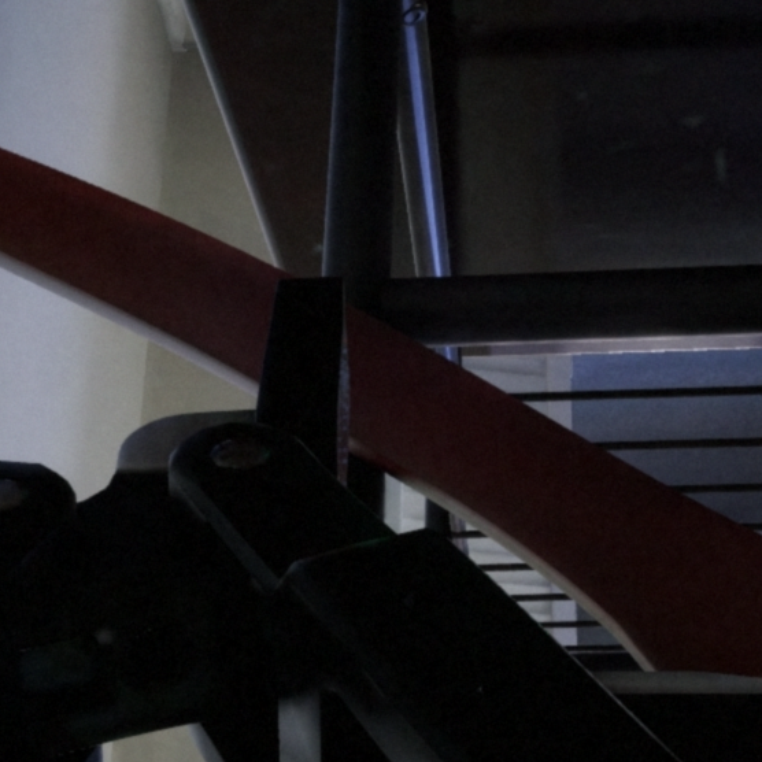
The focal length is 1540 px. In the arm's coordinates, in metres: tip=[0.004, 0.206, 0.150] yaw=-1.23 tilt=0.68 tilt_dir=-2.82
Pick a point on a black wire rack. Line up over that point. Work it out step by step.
Black wire rack: at (477, 313)
Where the gripper would land: above the picture
Error right in the picture ≈ -0.008 m
Error up in the picture ≈ -0.106 m
Picture right, in the arm's axes = (cos(yaw), sin(yaw)) = (cos(-1.23), sin(-1.23)) = (0.334, -0.942)
Picture up, in the arm's axes = (-sin(yaw), cos(yaw)) = (0.942, 0.334)
Move = error right · picture right + error up · picture up = -0.008 · (0.334, -0.942) + (-0.106) · (0.942, 0.334) = (-0.103, -0.028) m
New position = tip + move = (0.004, 0.206) + (-0.103, -0.028) = (-0.099, 0.178) m
Distance to move = √((-0.103)² + (-0.028)²) = 0.107 m
Lined up already (within 0.02 m)? 0.107 ≥ 0.02, so no
